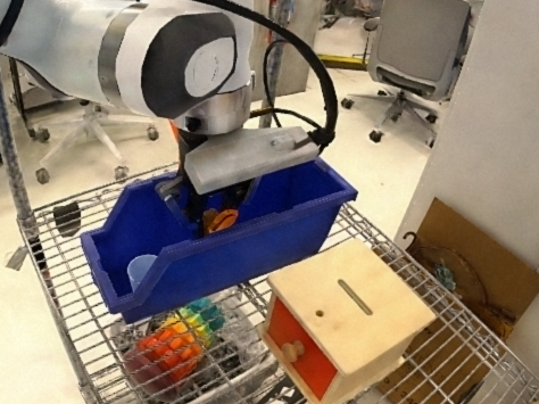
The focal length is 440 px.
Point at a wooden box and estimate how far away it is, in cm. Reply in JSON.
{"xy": [355, 340], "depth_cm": 45.0}
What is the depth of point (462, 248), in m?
1.241
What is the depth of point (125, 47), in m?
0.297
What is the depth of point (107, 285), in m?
0.513
